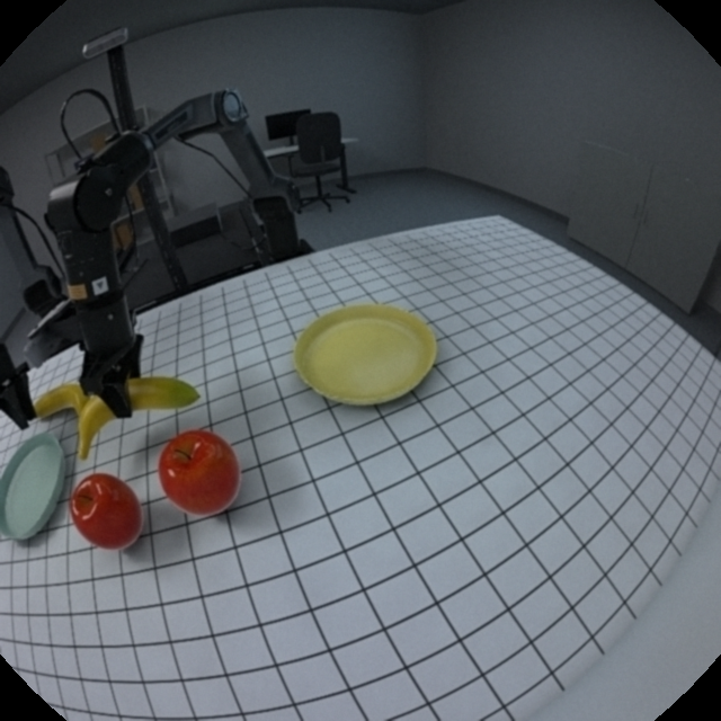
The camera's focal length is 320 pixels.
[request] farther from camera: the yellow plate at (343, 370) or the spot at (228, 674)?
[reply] the yellow plate at (343, 370)
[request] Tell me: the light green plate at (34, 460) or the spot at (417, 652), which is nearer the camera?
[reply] the spot at (417, 652)
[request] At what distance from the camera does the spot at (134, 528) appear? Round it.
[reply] about 23 centimetres
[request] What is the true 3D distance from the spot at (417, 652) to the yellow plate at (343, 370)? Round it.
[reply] about 32 centimetres
